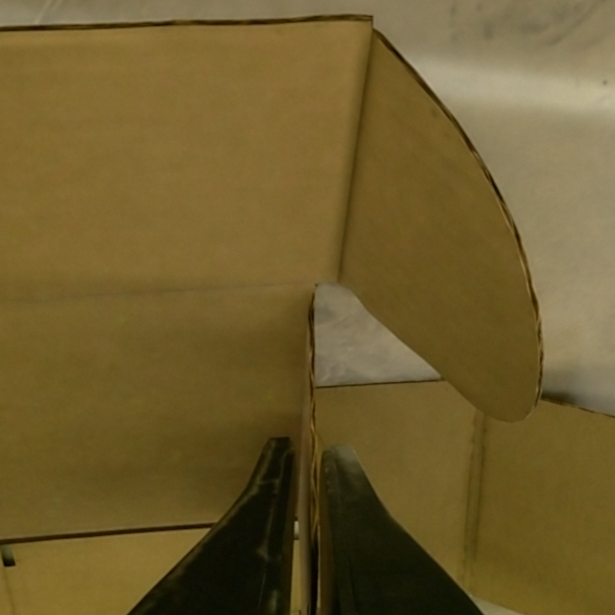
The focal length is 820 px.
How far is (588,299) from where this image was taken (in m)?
0.276

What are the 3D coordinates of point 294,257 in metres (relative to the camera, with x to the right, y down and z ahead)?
(-0.002, -0.009, 0.139)

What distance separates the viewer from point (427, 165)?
10.5 centimetres

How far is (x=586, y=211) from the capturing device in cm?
26.2

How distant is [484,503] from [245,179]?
219 millimetres

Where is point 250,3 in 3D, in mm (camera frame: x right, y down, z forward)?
(-16, -83, 224)

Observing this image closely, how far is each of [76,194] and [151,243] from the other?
0.054ft

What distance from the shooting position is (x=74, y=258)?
0.438ft

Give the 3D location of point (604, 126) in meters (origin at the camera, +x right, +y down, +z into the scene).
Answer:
(0.090, -0.055, 0.249)

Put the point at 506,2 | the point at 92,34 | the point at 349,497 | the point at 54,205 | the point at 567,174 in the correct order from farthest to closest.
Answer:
the point at 567,174 > the point at 506,2 > the point at 349,497 > the point at 54,205 > the point at 92,34

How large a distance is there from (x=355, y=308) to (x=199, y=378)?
109 millimetres

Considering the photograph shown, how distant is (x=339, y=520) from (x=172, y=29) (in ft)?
0.269

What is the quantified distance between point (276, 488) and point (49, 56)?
0.265ft

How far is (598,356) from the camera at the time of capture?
11.30 inches

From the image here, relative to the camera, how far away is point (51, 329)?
151mm

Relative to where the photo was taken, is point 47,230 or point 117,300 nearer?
point 47,230

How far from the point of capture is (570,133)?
0.817 feet

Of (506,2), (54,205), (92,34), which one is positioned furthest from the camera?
(506,2)

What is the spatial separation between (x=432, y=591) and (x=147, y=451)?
0.091 metres

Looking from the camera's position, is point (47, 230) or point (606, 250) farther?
point (606, 250)

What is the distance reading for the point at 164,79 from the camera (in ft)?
0.333

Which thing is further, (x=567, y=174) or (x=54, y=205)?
(x=567, y=174)

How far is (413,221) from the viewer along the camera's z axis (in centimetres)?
11.5
